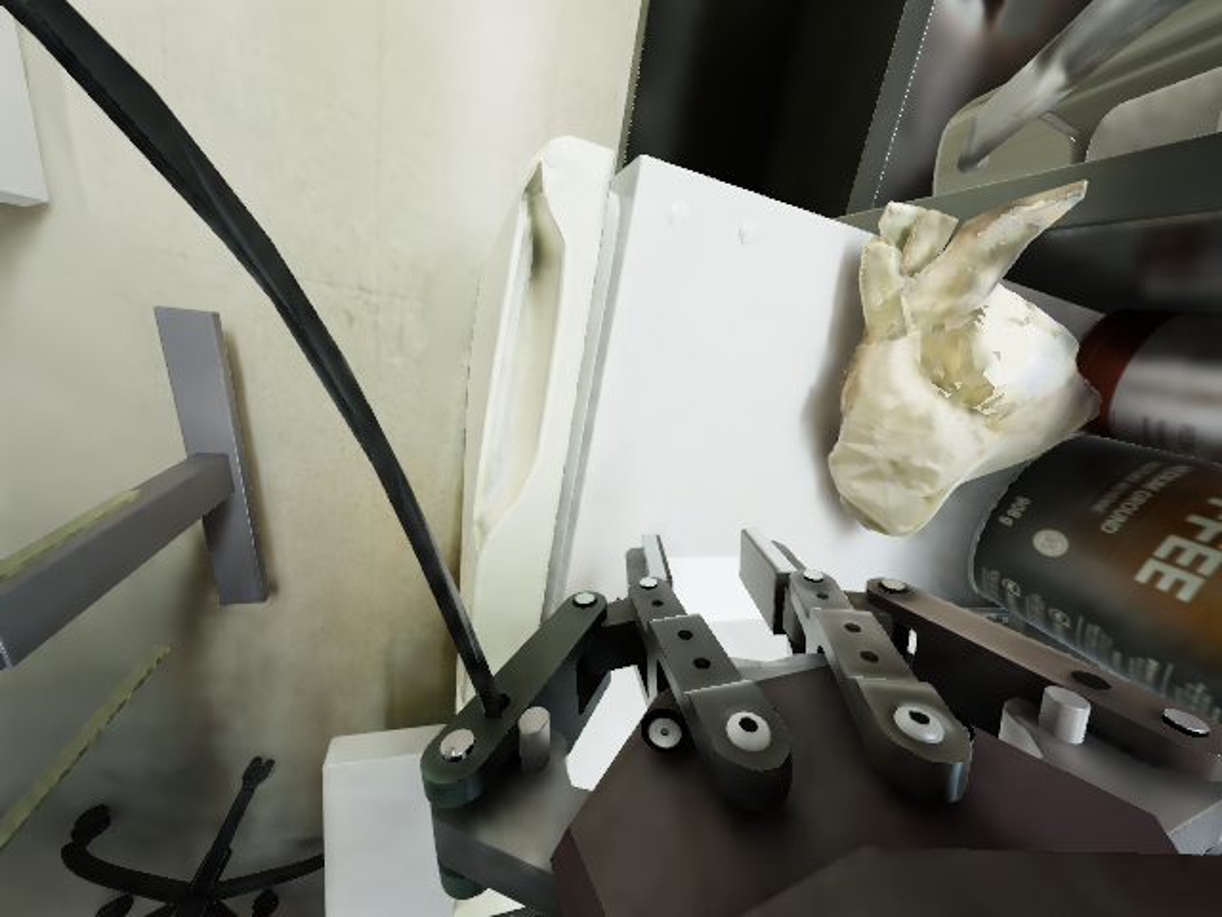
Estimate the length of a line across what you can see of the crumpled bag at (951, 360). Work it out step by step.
Physical size ≈ 11.2 cm
Edges: (845, 367), (1076, 353)
Size in the image = √((1076 − 845)² + (367 − 353)²) = 231 px
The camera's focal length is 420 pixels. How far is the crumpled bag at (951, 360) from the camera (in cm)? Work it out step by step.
Depth = focal length × physical size ÷ size in the image = 420 × 11.2 ÷ 231 = 20.4 cm
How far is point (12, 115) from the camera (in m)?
0.622
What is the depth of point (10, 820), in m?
0.351
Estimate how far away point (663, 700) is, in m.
0.085
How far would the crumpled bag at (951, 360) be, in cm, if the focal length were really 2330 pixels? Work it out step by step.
Depth = focal length × physical size ÷ size in the image = 2330 × 11.2 ÷ 231 = 113.0 cm
